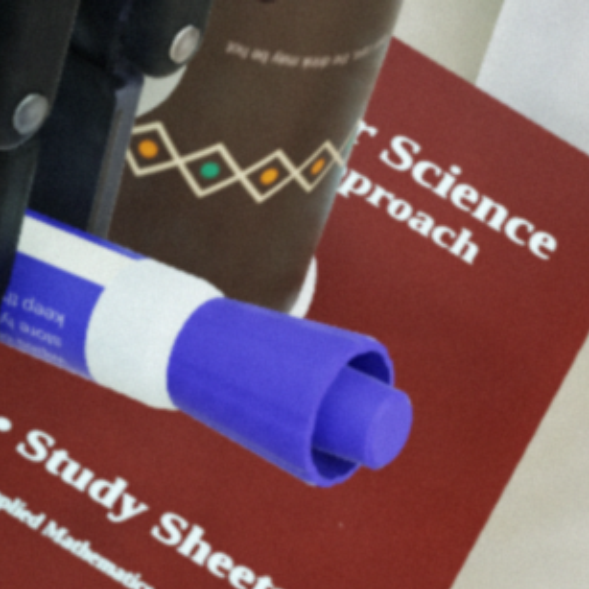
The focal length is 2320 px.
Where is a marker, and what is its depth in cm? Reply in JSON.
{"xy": [60, 300], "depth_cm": 28.9}
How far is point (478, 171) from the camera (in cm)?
57.8
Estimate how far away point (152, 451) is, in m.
0.470
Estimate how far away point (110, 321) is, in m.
0.286
